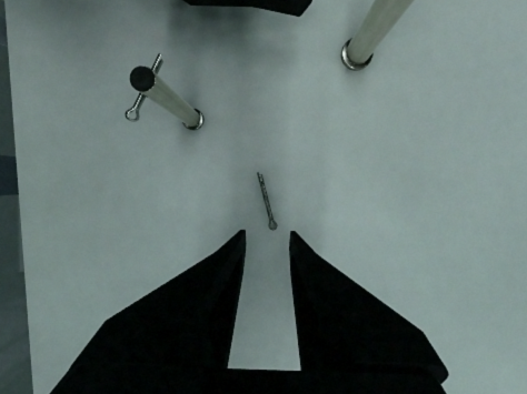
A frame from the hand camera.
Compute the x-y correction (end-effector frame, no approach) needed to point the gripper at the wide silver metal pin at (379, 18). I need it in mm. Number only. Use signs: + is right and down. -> 67, -123
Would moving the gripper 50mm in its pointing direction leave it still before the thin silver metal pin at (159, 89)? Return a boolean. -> false
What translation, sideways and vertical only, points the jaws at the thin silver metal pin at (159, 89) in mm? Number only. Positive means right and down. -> -59, -84
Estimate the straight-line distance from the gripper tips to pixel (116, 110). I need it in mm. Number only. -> 170
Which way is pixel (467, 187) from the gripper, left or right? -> right
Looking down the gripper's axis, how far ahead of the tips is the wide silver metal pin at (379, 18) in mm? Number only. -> 56
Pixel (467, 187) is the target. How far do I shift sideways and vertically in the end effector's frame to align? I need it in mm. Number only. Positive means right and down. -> 173, -11
